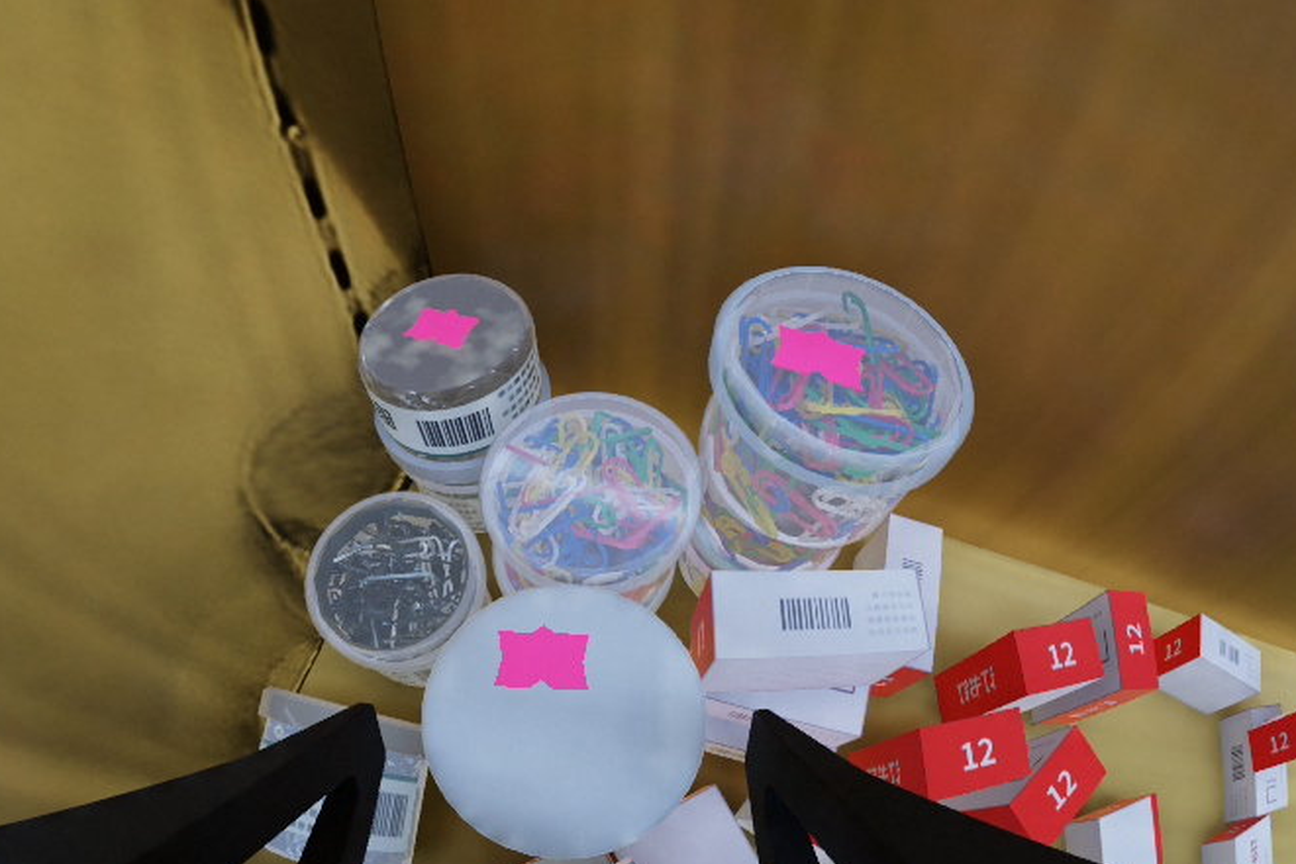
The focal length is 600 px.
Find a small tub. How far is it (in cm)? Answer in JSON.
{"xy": [467, 334], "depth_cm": 16.1}
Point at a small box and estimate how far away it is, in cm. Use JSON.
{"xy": [765, 647], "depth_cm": 12.2}
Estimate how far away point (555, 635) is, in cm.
12.0
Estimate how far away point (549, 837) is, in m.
0.10
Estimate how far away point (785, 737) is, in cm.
8.5
